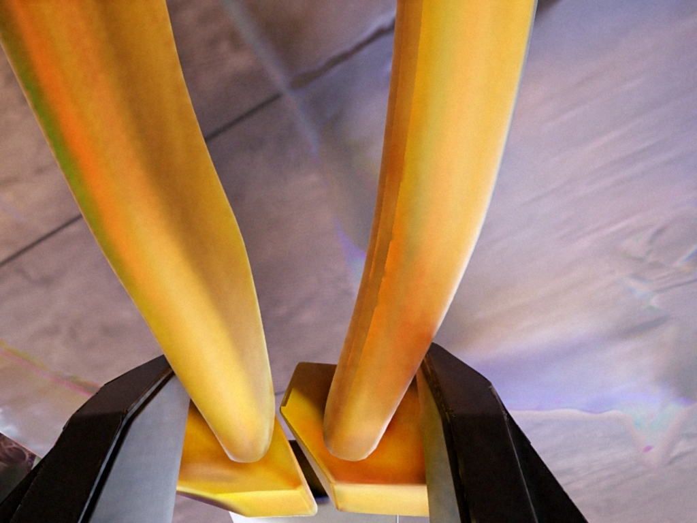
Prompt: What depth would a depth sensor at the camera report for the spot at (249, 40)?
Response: Around 123 mm.

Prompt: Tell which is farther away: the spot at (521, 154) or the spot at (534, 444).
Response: the spot at (534, 444)

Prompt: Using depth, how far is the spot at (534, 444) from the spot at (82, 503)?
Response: The distance is about 173 mm.

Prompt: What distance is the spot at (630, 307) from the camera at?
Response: Roughly 166 mm.

